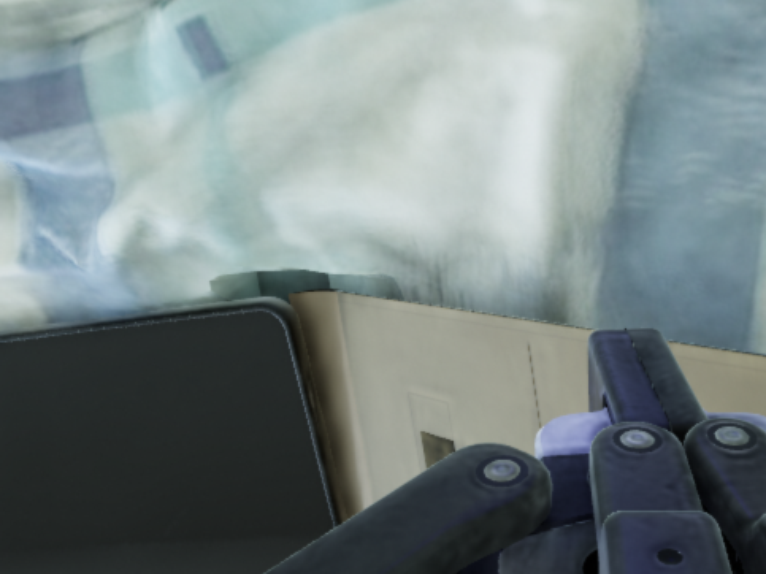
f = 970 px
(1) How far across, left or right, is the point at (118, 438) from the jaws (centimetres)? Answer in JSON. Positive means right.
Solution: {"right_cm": -18.1}
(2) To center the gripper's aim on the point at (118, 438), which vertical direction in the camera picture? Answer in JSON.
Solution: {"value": "down"}
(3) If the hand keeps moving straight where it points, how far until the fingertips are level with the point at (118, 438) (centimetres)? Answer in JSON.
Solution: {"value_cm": 24.6}
